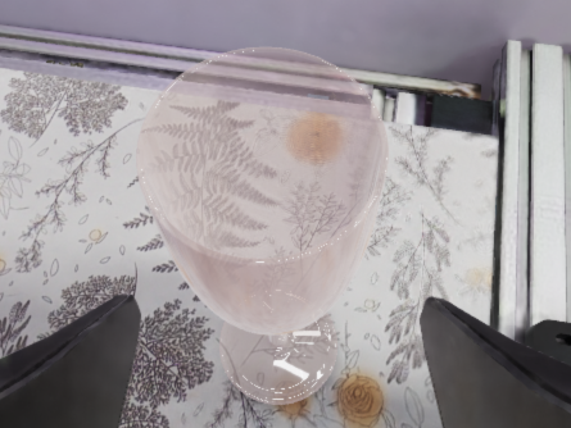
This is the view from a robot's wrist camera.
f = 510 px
Any idea how far the translucent pink wine glass at pixel (295, 217) is from the spot at pixel (105, 408)? Use m. Reply in plain English.
The actual distance between the translucent pink wine glass at pixel (295, 217) and the spot at pixel (105, 408) is close to 0.091 m.
I want to know how far the spot at pixel (103, 104) is from the camera. Use m. Reply in plain English.
The camera is separated from the spot at pixel (103, 104) by 0.373 m.
What's the depth to the spot at pixel (202, 336)? Use m. Reply in plain English.
The depth of the spot at pixel (202, 336) is 0.300 m.
